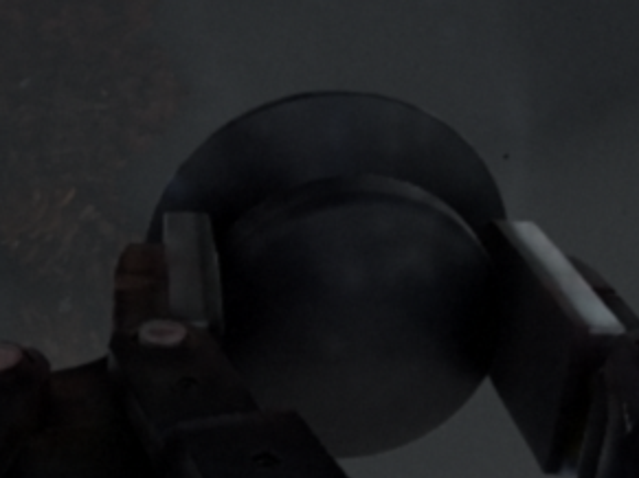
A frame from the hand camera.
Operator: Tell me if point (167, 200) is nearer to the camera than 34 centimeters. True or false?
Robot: true
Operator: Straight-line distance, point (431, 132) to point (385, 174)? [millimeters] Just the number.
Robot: 10
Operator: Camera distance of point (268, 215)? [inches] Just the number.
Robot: 6.0
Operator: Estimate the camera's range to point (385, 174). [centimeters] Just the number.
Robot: 16.8
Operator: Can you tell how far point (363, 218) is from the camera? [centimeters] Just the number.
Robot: 15.1
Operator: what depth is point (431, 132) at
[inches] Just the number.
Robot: 6.7
